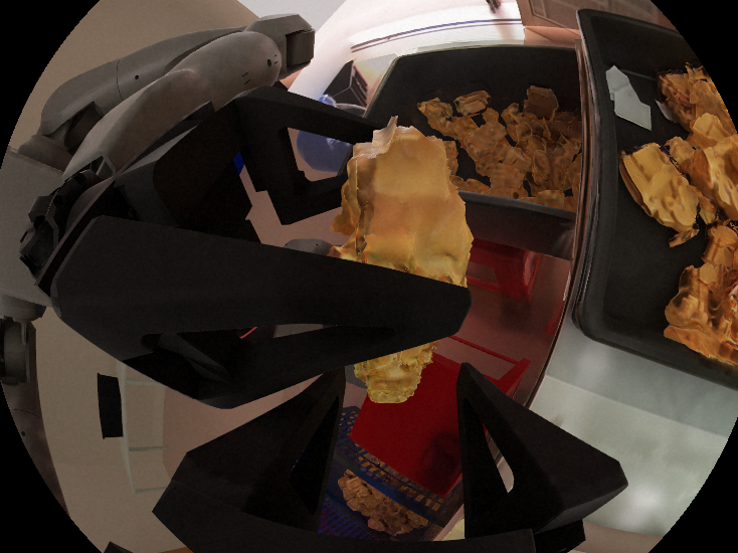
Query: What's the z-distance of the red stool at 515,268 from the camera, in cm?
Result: 60.2 centimetres
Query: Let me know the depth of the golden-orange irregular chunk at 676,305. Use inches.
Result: 4.4 inches
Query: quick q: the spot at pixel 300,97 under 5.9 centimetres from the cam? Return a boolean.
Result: False
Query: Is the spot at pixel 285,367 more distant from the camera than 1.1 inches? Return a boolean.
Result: True
